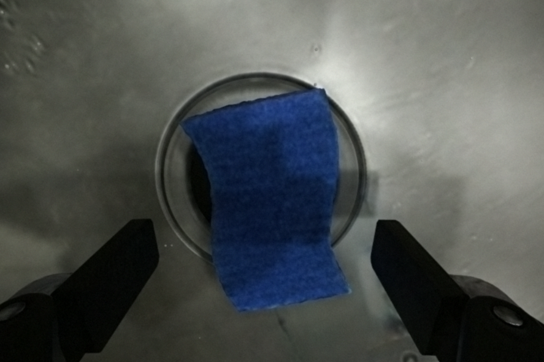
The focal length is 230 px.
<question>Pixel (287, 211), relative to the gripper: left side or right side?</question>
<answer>right</answer>
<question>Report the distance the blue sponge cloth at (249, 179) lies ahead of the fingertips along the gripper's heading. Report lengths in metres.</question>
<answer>roughly 0.013 metres</answer>
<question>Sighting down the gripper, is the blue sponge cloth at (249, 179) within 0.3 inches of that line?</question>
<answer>no</answer>
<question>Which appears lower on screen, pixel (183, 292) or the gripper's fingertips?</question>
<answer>pixel (183, 292)</answer>
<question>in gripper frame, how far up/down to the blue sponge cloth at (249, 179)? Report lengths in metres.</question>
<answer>up by 0.016 metres</answer>
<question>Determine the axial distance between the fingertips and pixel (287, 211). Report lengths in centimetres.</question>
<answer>roughly 1.1 centimetres</answer>
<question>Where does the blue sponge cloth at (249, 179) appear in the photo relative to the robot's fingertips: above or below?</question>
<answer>above</answer>
